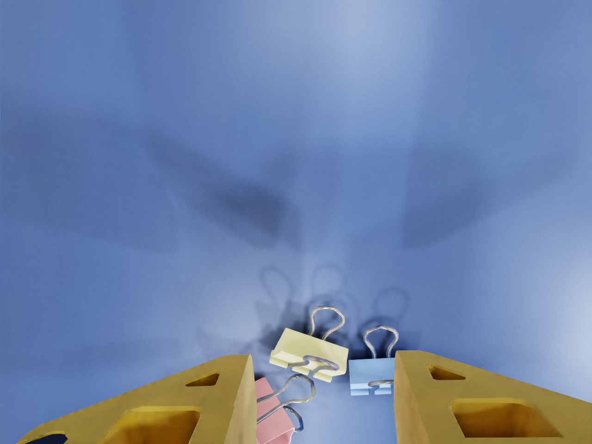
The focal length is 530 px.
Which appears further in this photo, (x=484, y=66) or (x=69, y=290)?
(x=69, y=290)

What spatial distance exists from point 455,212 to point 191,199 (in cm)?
5.0

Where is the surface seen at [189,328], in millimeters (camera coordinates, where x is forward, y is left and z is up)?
(117, 23, -23)

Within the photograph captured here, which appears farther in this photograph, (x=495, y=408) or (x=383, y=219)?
(x=383, y=219)

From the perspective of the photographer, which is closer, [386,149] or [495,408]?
[495,408]

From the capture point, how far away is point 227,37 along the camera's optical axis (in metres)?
0.086

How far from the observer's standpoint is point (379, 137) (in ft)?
0.308

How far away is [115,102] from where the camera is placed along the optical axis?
9.2 cm

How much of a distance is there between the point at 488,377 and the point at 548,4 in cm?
5.7

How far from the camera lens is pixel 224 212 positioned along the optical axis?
102mm

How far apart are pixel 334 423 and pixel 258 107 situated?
0.267 ft

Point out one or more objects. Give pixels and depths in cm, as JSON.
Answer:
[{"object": "yellow binder clip", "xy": [306, 356], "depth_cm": 10.4}, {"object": "pink binder clip", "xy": [279, 426], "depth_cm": 11.3}, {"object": "blue binder clip", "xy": [360, 374], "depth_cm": 11.5}]

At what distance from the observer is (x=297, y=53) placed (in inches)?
3.42

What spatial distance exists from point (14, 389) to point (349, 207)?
9.3 centimetres

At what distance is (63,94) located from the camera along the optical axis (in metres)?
0.091

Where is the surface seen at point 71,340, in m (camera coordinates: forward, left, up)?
(0.120, 0.050, -0.026)

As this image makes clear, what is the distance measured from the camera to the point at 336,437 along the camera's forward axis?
5.28 inches

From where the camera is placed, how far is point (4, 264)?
11.0cm
